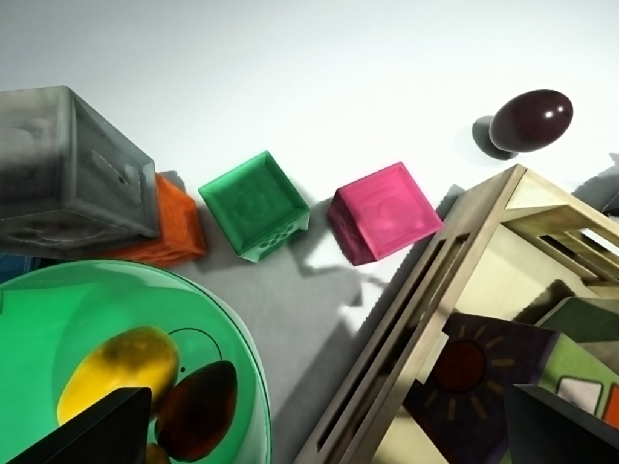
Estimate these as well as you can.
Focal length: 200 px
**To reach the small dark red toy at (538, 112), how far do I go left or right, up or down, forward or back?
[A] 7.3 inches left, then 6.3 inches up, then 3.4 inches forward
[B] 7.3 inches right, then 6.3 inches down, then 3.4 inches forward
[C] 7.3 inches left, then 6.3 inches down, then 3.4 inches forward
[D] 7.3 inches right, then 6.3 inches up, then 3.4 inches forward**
D

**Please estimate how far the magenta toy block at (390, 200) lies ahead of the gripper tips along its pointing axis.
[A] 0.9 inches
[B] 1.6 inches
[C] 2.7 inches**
C

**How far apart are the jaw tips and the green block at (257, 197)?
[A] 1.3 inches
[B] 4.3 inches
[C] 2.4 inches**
B

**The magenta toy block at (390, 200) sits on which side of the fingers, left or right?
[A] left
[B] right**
B

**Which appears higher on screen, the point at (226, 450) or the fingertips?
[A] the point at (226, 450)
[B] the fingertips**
B

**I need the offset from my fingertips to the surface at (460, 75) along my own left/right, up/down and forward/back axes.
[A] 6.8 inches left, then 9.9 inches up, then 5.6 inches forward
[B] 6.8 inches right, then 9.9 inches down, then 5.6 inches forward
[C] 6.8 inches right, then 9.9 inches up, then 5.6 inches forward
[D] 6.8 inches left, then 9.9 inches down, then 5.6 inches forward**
C

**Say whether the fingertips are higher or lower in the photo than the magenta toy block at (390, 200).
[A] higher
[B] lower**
B

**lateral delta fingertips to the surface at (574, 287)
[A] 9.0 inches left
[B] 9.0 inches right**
B

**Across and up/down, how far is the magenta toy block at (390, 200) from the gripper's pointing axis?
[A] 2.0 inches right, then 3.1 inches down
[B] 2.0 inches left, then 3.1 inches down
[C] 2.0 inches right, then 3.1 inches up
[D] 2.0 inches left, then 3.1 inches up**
C

